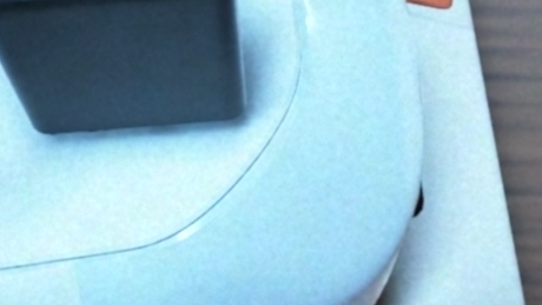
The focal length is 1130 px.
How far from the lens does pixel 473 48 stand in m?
0.134

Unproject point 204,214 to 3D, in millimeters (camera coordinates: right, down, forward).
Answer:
(-5, 5, 83)

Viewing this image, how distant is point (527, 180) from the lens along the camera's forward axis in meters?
0.148

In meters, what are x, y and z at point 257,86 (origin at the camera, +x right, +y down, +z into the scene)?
(-0.001, -0.005, 0.086)

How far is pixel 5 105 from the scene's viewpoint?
86 millimetres

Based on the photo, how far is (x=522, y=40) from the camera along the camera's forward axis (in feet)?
0.514

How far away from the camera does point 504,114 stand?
152 mm

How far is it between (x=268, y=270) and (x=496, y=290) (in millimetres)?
42

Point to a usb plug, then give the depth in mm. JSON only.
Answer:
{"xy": [105, 15], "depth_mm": 69}

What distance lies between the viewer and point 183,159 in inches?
3.31

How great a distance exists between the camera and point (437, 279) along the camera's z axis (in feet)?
0.384

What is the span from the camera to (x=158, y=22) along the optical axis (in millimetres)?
70

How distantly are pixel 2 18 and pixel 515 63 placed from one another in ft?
0.329
